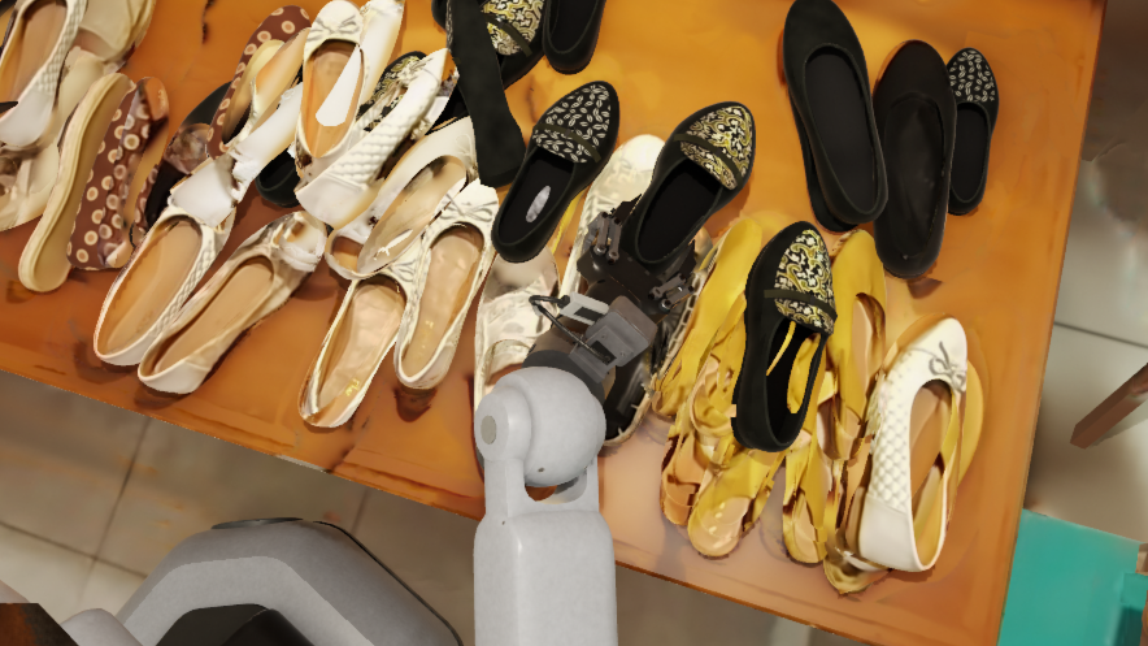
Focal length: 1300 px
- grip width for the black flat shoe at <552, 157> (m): 0.07
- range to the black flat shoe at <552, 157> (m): 1.39
